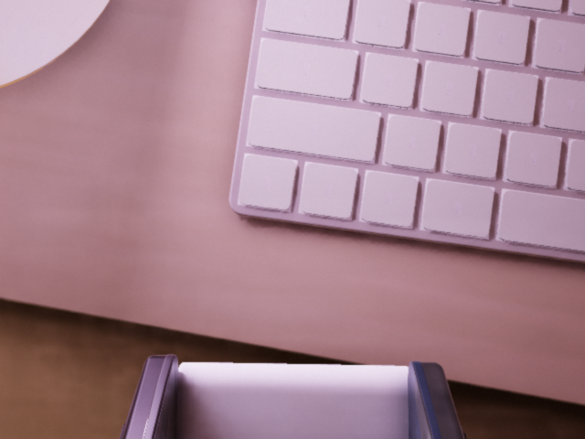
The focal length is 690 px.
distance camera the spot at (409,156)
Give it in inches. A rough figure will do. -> 8 inches
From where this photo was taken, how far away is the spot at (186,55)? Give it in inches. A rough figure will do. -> 9 inches
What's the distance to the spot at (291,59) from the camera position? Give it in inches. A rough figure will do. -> 9 inches
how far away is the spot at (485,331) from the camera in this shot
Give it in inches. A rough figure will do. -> 8 inches
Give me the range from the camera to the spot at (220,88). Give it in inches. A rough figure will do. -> 9 inches
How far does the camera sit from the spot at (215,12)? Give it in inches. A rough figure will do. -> 9 inches
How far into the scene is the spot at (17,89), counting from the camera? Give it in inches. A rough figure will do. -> 9 inches
